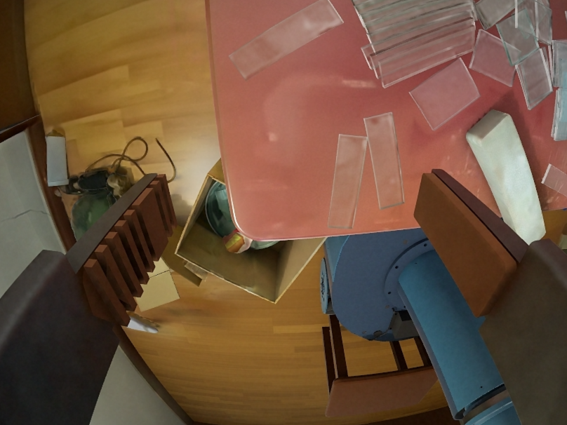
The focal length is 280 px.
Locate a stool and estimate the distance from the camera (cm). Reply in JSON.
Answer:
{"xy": [367, 396], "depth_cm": 70.0}

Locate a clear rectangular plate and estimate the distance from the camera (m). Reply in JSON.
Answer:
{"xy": [504, 1], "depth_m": 0.144}

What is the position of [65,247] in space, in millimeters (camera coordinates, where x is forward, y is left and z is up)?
(879, 885, -153)

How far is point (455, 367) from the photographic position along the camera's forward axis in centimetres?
36.7

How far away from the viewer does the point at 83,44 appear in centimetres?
59.7

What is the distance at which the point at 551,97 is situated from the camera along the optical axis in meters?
0.189

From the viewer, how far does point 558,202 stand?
25.1cm

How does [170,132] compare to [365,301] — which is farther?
[170,132]

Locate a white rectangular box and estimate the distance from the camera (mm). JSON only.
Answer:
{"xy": [57, 146], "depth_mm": 738}

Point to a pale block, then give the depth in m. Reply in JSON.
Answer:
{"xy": [513, 192], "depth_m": 0.217}

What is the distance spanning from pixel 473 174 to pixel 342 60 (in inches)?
7.03

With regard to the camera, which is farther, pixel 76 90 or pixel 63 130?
pixel 63 130

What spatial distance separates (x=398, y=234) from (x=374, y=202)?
0.373 metres

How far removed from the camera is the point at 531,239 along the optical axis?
0.246 metres

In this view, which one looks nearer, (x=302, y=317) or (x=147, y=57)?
(x=147, y=57)

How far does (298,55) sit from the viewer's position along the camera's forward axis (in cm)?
19.7

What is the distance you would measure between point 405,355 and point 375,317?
839mm

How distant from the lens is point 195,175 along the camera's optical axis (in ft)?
2.658

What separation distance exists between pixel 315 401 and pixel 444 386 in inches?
58.88

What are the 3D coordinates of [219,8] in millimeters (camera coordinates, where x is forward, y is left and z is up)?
(178, 55, 165)

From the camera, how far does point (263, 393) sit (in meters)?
1.477
